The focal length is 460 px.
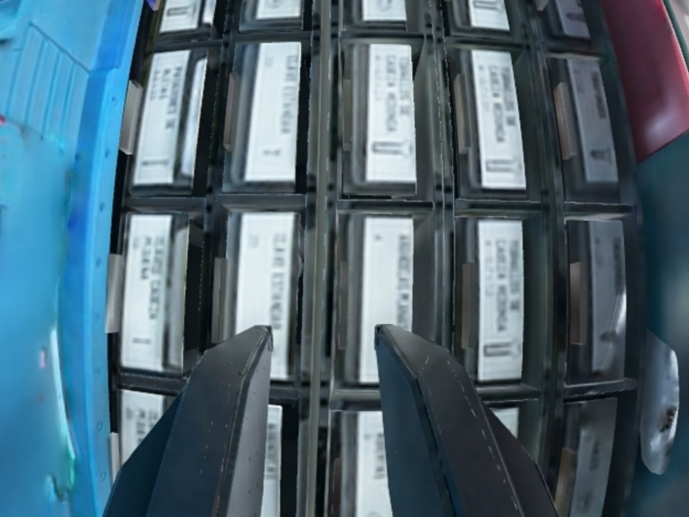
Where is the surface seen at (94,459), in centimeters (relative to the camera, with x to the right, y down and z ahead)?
(-6.6, 5.6, 10.3)

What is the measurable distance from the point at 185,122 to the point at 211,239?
0.118 feet

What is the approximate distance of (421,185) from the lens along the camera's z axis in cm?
14.3

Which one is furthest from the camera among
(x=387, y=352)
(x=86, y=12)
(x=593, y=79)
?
(x=593, y=79)

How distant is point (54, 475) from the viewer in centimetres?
9.5

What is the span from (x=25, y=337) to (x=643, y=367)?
169 mm

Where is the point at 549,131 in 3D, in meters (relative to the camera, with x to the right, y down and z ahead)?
(0.062, -0.037, 0.124)

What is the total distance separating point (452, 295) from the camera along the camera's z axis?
4.68 inches

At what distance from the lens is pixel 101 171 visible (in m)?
0.110

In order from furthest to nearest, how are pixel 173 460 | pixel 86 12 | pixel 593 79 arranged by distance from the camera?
pixel 593 79
pixel 86 12
pixel 173 460

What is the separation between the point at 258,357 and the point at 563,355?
0.294 feet

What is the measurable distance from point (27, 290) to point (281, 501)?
115 millimetres

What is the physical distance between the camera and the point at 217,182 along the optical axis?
12.4 centimetres

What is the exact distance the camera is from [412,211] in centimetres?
12.1

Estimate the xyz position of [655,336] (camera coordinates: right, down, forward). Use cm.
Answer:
(9.8, 2.6, 12.0)

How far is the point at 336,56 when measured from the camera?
126 millimetres

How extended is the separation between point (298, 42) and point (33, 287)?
0.101 metres

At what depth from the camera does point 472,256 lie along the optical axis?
122mm

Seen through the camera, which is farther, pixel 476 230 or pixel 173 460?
pixel 476 230

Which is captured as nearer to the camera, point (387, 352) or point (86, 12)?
point (387, 352)

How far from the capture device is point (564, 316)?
11.9 cm

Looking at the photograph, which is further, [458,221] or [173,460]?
[458,221]
